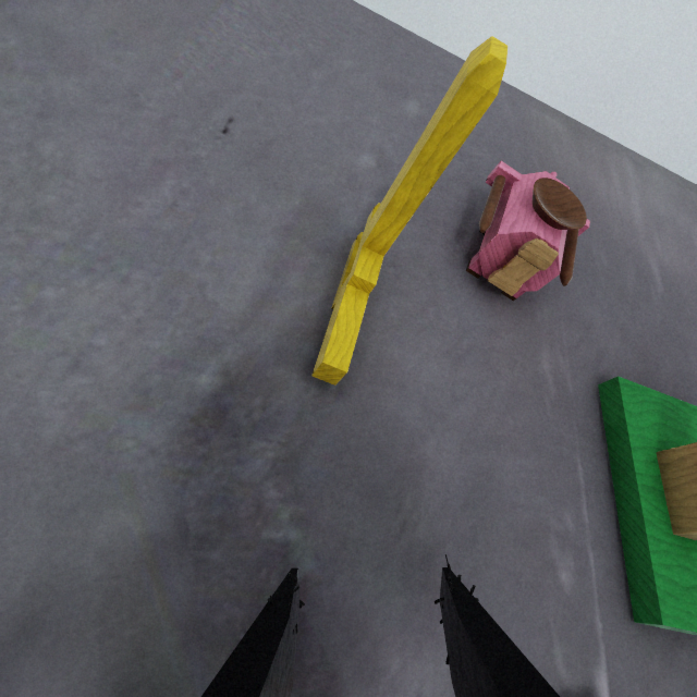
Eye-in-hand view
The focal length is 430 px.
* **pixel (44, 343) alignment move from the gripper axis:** Left 125 mm and up 33 mm
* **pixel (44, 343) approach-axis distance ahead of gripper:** 85 mm
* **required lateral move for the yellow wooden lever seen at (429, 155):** Right
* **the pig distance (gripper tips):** 213 mm
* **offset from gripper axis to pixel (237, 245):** Left 62 mm and up 64 mm
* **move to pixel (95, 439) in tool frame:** Left 100 mm, up 1 mm and forward 66 mm
